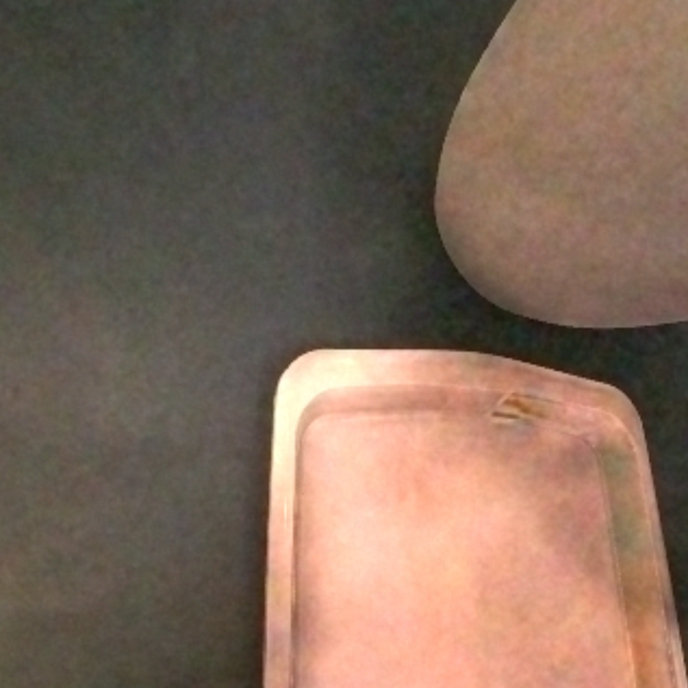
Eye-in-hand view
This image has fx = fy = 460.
Operator: How much farther into the scene does pixel (x=587, y=459) lie than pixel (x=593, y=59)? Reply in plain English.
Robot: The front-to-back separation from pixel (x=593, y=59) back to pixel (x=587, y=459) is 75 mm.
Operator: Who's farther from the camera here, pixel (x=400, y=40) or pixel (x=491, y=287)? Reply in plain English.
Robot: In terms of distance to the camera, between pixel (x=400, y=40) and pixel (x=491, y=287) the larger belongs to pixel (x=400, y=40).
Operator: Estimate depth: pixel (x=593, y=33). Reply in plain English.
Robot: The camera sees pixel (x=593, y=33) at a depth of 113 mm.
Operator: Guess how far pixel (x=129, y=192) is from the lens. Reply in plain English.
Robot: The camera depth at pixel (x=129, y=192) is 135 mm.
Operator: So how far away from us is pixel (x=313, y=296) in this picture? Reply in plain English.
Robot: Pixel (x=313, y=296) sits 155 mm from the camera.
Operator: What is the true 3D distance from pixel (x=400, y=40) to pixel (x=593, y=59)? Reply in plain English.
Robot: The segment joining pixel (x=400, y=40) and pixel (x=593, y=59) has a length of 123 mm.
